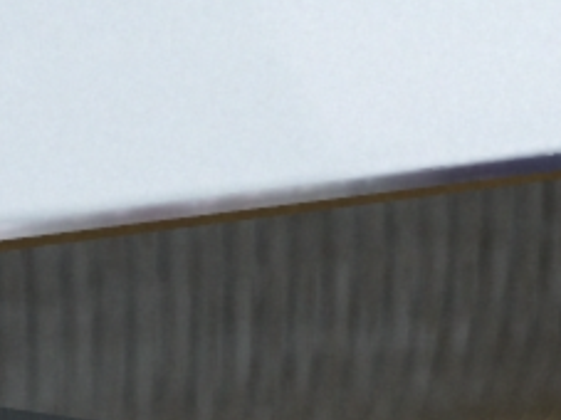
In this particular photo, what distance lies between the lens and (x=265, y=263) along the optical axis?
599 millimetres

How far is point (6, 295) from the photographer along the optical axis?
58.8 centimetres

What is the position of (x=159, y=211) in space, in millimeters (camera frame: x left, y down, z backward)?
(14, 0, -382)

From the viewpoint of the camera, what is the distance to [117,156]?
388mm

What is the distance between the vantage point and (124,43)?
16.08 inches

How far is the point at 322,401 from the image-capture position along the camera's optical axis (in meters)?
0.629

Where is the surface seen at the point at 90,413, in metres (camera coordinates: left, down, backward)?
(0.035, 0.037, -0.615)

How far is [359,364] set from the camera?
2.041 ft

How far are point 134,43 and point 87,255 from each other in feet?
0.600

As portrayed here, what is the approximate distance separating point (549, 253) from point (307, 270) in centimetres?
4.7

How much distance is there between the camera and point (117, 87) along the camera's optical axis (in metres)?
0.400

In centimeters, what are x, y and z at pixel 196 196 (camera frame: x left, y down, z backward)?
(1.0, -0.2, -38.2)

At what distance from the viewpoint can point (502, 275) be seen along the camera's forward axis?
0.615 meters

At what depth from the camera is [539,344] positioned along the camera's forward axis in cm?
63.3
